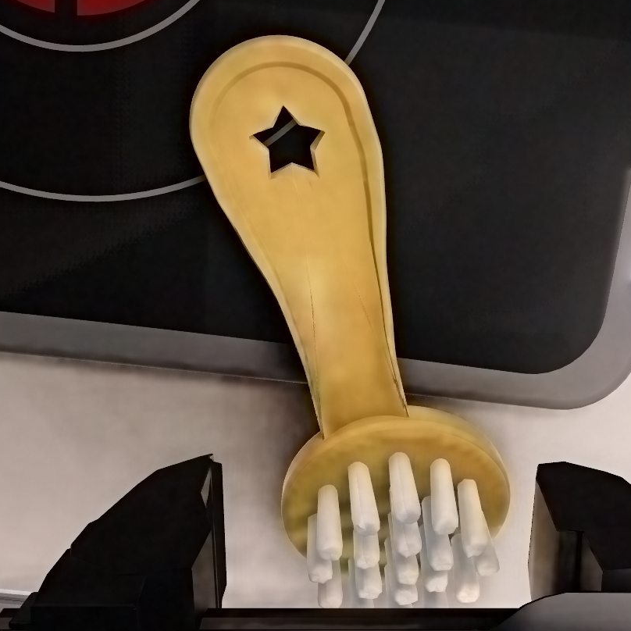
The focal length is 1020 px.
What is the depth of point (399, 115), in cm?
17.0
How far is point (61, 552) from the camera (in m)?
0.20
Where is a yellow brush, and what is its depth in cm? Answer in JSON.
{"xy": [447, 500], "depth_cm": 16.4}
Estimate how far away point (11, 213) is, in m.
0.18
